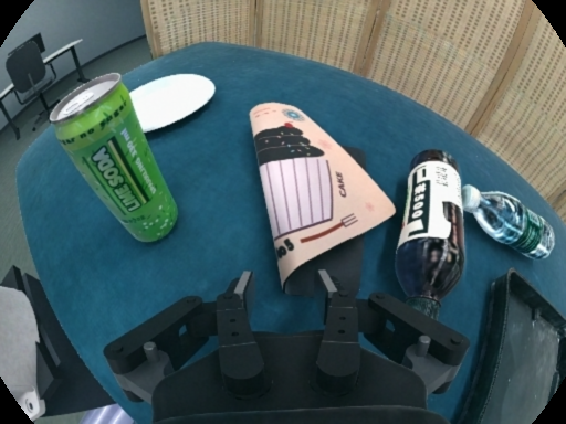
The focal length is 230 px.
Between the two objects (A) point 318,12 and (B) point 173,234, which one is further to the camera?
(A) point 318,12

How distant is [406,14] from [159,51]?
805mm

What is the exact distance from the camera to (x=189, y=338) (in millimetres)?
95

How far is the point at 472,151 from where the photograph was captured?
34.6cm

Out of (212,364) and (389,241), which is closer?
(212,364)

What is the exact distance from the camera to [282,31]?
728 millimetres

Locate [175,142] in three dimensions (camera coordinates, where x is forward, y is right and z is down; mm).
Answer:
(274, -147, -94)

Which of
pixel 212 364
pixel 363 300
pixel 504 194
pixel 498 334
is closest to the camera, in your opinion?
pixel 212 364

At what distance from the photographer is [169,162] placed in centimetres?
25.3

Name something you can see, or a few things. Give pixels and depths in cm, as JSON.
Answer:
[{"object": "white plate", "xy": [153, 104], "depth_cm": 33.3}, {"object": "green can", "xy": [118, 160], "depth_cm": 11.2}, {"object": "dark brown bottle", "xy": [439, 190], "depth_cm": 17.7}, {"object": "pink folded card", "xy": [320, 216], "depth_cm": 16.7}, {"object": "clear plastic bottle", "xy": [520, 228], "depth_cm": 17.7}]

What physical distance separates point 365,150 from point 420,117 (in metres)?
0.225

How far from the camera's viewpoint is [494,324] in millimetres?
145

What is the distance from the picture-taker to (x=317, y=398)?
4.6cm

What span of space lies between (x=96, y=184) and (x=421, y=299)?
24.5 cm

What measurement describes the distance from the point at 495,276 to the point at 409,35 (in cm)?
77.2

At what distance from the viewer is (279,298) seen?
17.8cm

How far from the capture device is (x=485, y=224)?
209 millimetres

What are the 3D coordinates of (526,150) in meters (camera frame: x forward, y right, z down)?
(0.463, 0.915, -0.230)
